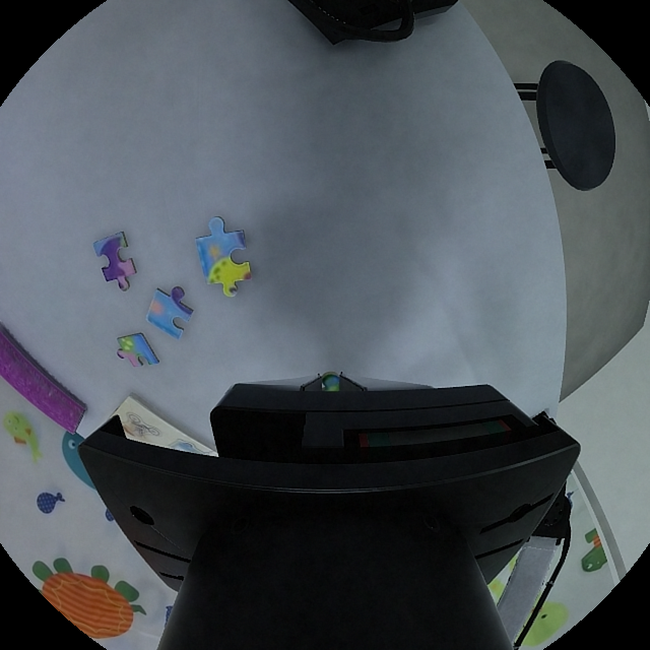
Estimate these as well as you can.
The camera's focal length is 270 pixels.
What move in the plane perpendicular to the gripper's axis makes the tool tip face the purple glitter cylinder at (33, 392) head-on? 0.326m left and 0.048m down.
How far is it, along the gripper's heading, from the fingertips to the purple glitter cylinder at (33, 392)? 0.018m.
